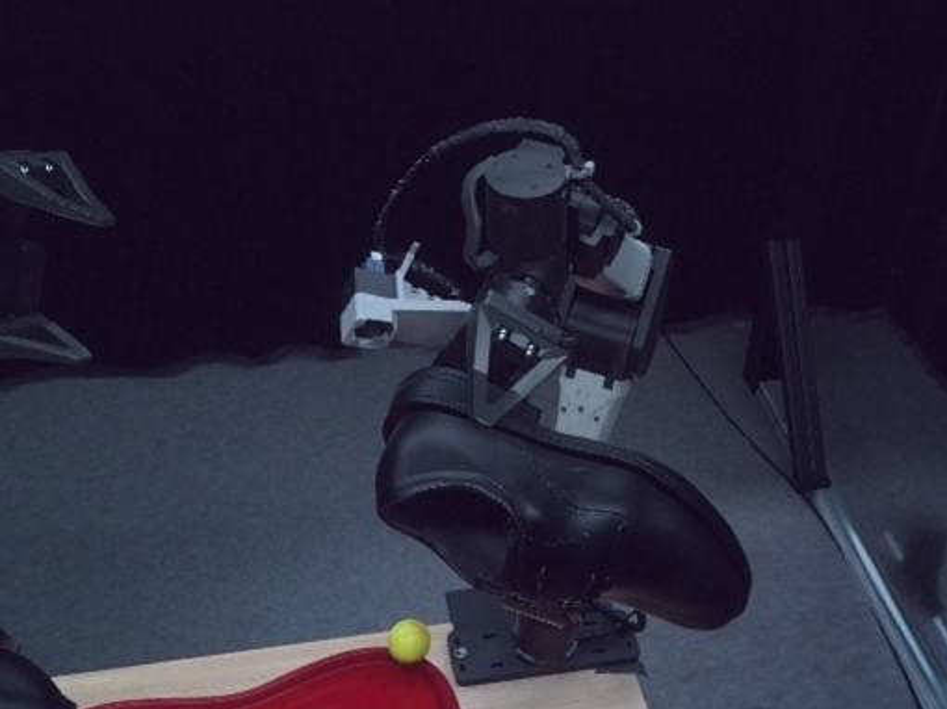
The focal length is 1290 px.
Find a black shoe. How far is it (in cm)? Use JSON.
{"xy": [450, 485], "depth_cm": 78.0}
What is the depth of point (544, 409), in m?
2.828
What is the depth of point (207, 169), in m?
2.553
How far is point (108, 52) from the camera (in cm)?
233.0
